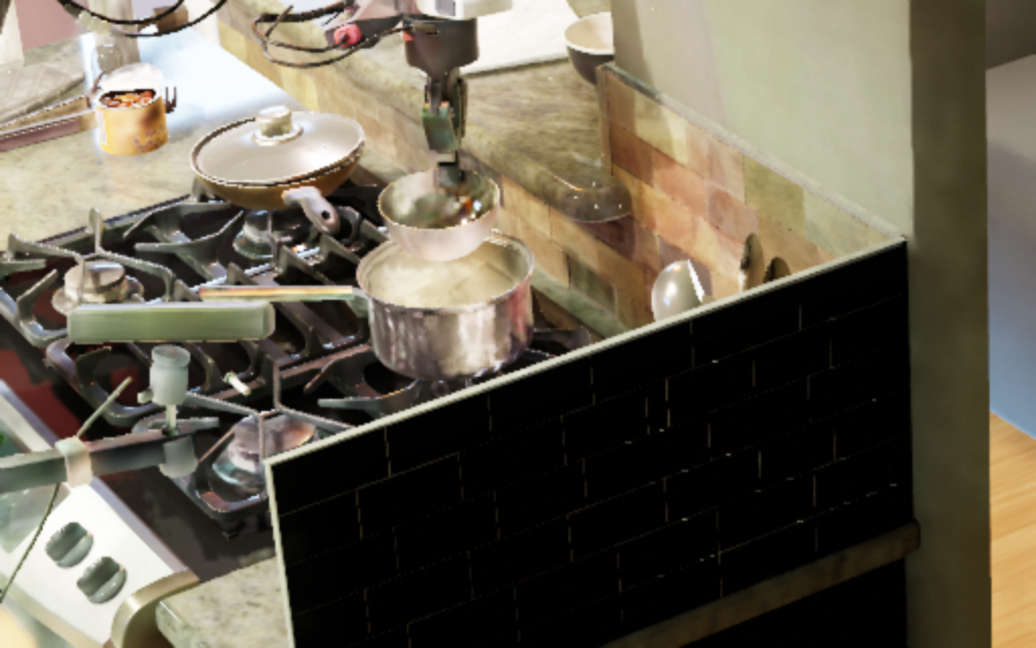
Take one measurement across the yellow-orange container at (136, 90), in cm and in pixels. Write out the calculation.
Actual span: about 8.3 cm
Opposite edges: (95, 113), (163, 106)
Span in pixels = sqrt((163 - 95)^2 + (113 - 106)^2) = 68 px
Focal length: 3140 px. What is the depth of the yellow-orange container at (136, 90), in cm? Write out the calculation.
Depth = focal length * actual span / span in pixels = 3140 * 8.3 / 68 = 383.3 cm
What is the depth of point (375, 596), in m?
2.65
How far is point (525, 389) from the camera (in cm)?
265.3
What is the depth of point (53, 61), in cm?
411.8
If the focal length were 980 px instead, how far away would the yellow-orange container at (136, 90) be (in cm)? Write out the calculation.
Depth = focal length * actual span / span in pixels = 980 * 8.3 / 68 = 119.6 cm
